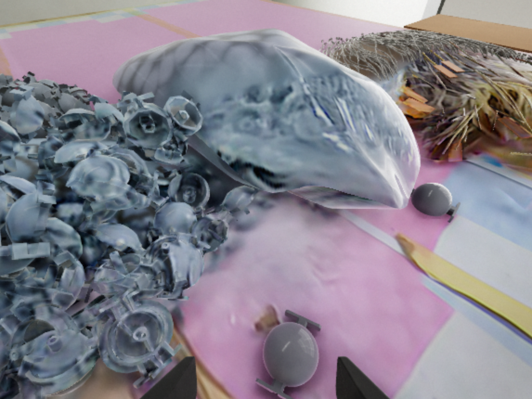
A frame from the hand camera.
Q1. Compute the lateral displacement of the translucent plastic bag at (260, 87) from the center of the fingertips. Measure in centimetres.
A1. 0.5cm to the left

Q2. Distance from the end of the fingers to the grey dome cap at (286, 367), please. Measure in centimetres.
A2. around 2.0cm

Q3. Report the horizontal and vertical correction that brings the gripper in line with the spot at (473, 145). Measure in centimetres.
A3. 16.4cm to the right and 7.2cm up

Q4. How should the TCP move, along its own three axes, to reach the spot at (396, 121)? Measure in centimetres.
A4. 7.8cm to the right, 8.7cm up and 9.2cm forward

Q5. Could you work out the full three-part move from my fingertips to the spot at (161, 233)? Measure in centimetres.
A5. 5.5cm to the left, 2.9cm up and 5.5cm forward

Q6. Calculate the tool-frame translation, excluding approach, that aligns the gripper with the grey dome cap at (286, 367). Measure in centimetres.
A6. 0.8cm to the right and 1.3cm down

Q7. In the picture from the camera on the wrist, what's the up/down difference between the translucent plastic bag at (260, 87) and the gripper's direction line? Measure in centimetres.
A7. 10.6cm up

